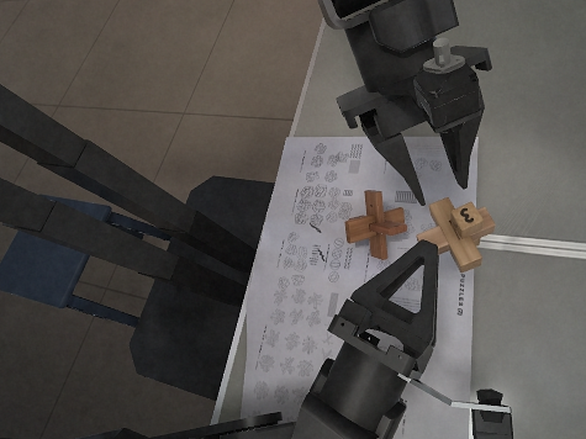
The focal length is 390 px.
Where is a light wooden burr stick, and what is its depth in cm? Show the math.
Location: (465, 213)
Opposite edges: (459, 207), (473, 234)
Size in the image = sqrt((473 - 459)^2 + (234 - 207)^2) = 30 px
Physical size: about 2.6 cm
Distance from the camera = focal length * physical size / size in the image = 390 * 2.6 / 30 = 33.8 cm
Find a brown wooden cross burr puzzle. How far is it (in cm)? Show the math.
Location: (384, 226)
Opposite edges: (371, 224), (405, 231)
Size in the image = sqrt((405 - 371)^2 + (231 - 224)^2) = 35 px
Physical size: about 4.3 cm
Distance from the camera = focal length * physical size / size in the image = 390 * 4.3 / 35 = 47.9 cm
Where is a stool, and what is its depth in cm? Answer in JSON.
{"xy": [45, 274], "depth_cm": 101.4}
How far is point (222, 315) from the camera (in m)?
1.061
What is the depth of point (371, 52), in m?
0.256
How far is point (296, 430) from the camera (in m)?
0.273
